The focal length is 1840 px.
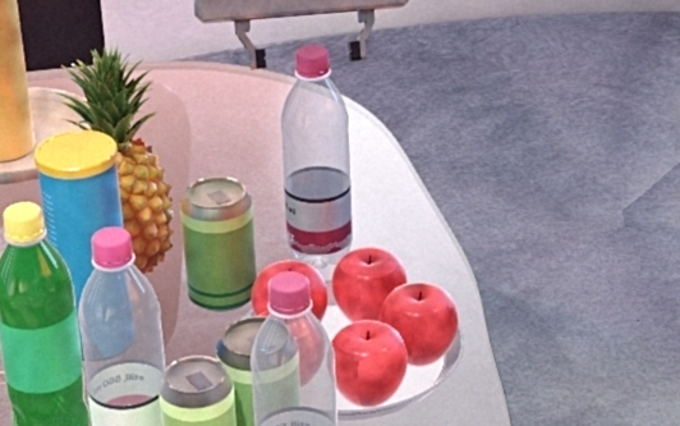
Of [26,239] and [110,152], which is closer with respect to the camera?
[26,239]

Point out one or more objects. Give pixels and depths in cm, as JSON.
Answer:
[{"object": "green soda bottle", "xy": [31, 314], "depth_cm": 144.7}, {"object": "pineapple", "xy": [148, 225], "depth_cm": 173.5}, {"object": "water bottle", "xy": [324, 204], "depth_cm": 173.4}]

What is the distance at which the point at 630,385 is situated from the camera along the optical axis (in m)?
2.252

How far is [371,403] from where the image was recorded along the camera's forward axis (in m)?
1.563

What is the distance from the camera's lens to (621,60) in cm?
304.5

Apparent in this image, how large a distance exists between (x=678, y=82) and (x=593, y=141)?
0.252 m

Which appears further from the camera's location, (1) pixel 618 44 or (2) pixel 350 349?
(1) pixel 618 44

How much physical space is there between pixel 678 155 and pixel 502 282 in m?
0.450

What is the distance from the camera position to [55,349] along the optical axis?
1469 mm

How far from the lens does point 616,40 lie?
122.62 inches

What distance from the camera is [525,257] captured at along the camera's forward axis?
2516 millimetres

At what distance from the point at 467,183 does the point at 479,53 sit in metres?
0.448

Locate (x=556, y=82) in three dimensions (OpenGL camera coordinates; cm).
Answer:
(35.1, 21.1, -298.1)

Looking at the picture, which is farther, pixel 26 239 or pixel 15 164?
pixel 15 164

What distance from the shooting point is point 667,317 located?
2379 millimetres

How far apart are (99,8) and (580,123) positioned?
0.809m

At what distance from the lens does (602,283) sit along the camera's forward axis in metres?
2.455

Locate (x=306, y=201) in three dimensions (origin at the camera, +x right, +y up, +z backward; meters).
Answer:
(-0.032, 0.011, -1.734)
